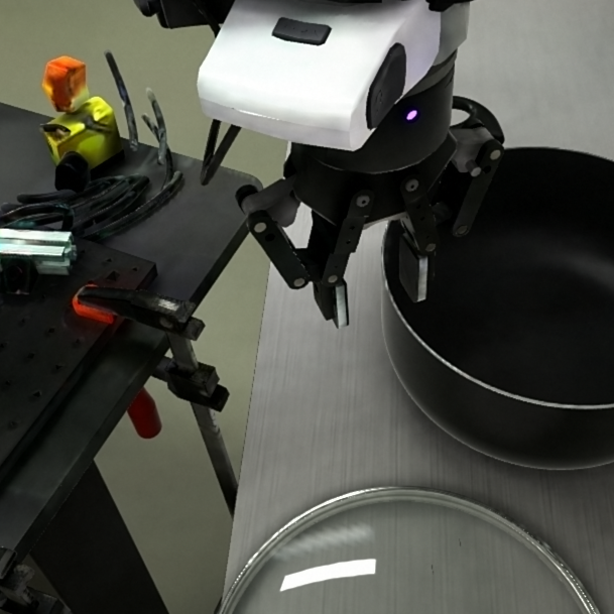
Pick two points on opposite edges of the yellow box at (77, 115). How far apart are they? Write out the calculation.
Physical span ≈ 11.1 cm
Endpoints: (65, 56), (91, 178)
Apparent span = √((91 - 65)² + (178 - 56)²) = 125 px
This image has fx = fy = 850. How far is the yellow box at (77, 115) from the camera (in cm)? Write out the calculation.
Depth = focal length · physical span / apparent span = 850 · 11.1 / 125 = 75.5 cm
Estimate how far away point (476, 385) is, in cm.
52.7
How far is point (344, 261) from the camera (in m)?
0.431
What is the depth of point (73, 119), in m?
0.756
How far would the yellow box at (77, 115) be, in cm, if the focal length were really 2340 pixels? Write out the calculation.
Depth = focal length · physical span / apparent span = 2340 · 11.1 / 125 = 207.8 cm
